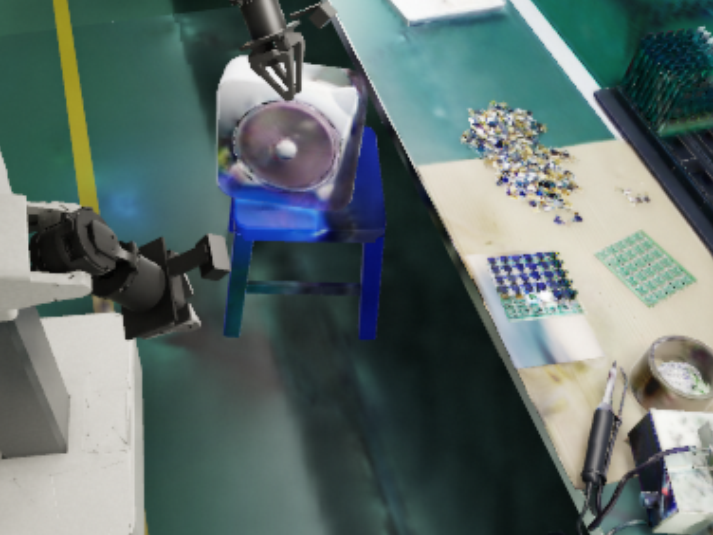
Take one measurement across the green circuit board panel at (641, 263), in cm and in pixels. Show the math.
Physical size ≈ 11.1 cm
Edge pixels: (617, 241), (674, 295)
Size in pixels = √((674 − 617)² + (295 − 241)²) = 79 px
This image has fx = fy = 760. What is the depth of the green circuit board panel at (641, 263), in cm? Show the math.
Distance = focal length × physical size ÷ size in pixels = 760 × 11.1 ÷ 79 = 106.8 cm
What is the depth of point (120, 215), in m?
2.137
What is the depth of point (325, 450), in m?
1.716
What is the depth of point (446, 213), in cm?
118.1
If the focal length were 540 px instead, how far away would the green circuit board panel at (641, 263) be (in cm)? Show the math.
Distance = focal length × physical size ÷ size in pixels = 540 × 11.1 ÷ 79 = 75.9 cm
